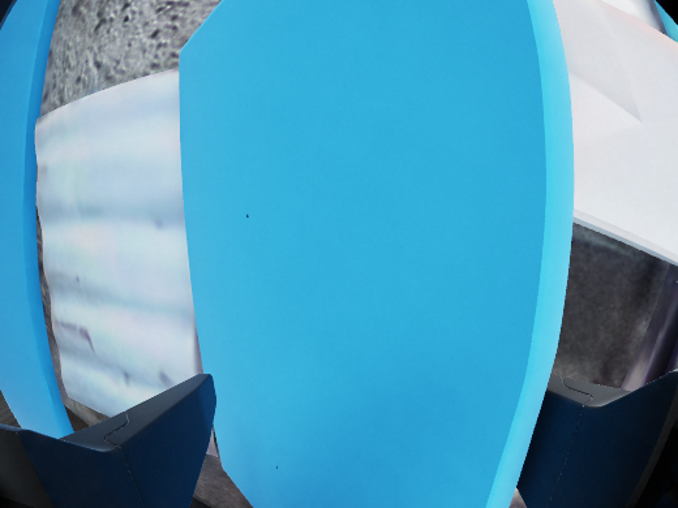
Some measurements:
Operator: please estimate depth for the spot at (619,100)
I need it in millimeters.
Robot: 96
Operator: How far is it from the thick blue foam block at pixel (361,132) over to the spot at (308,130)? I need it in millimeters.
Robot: 21
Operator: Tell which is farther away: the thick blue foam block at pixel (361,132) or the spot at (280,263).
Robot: spot at (280,263)
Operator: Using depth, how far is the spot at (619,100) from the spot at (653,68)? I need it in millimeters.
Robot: 22
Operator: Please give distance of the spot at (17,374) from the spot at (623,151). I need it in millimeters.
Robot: 534
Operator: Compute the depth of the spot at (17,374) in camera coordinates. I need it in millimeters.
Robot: 293
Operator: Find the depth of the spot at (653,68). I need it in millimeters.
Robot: 87
